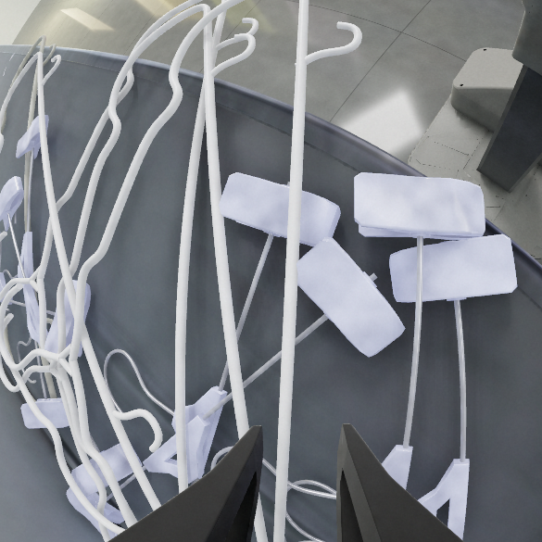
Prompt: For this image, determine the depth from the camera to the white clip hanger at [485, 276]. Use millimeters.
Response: 107

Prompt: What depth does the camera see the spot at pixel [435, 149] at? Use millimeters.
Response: 918

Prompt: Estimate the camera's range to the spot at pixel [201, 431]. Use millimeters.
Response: 154

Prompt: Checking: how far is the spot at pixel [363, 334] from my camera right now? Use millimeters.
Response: 130

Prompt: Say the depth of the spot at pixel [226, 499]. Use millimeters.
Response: 57

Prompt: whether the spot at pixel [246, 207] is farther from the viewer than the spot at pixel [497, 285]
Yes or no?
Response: Yes

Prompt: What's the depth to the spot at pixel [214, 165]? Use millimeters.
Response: 156

